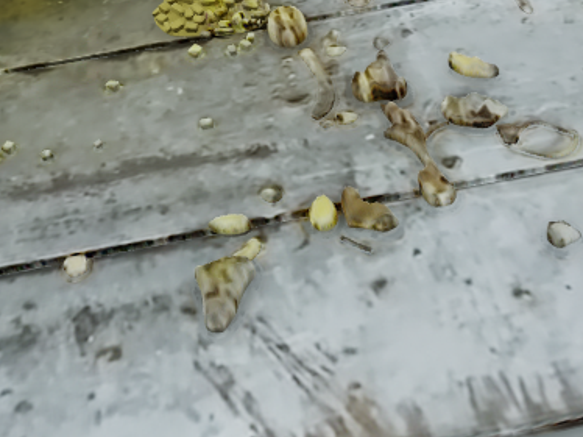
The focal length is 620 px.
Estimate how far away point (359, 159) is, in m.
0.21
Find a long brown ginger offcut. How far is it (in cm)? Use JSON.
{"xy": [440, 197], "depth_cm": 19.4}
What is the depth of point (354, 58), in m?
0.23
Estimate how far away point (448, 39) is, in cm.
23.7
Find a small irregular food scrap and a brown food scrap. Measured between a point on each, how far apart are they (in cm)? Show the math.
Small irregular food scrap: pixel (469, 110), depth ≈ 21.3 cm
Brown food scrap: pixel (359, 217), depth ≈ 19.2 cm
Difference across the image ≈ 5.4 cm
Depth difference = 21.3 - 19.2 = 2.1 cm
Straight-line distance = √(difference across the image² + depth difference²) = √(5.4² + 2.1²) = 5.8 cm
